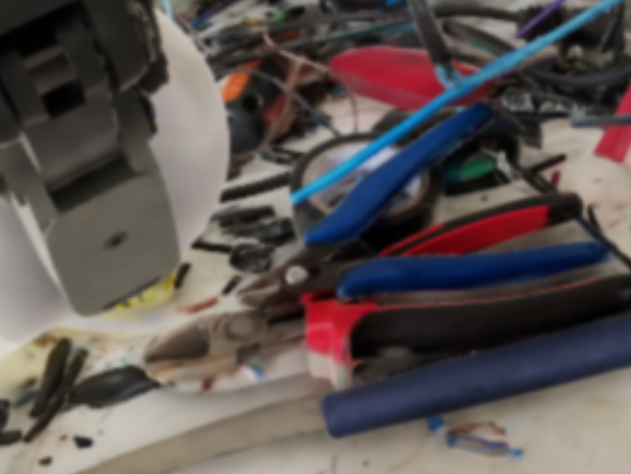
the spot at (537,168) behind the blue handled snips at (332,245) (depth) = 5.8 cm
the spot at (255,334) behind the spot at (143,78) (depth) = 16.8 cm
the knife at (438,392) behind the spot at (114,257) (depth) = 13.0 cm
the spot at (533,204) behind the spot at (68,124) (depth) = 22.5 cm
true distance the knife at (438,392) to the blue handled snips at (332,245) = 6.5 cm
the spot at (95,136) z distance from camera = 12.3 cm
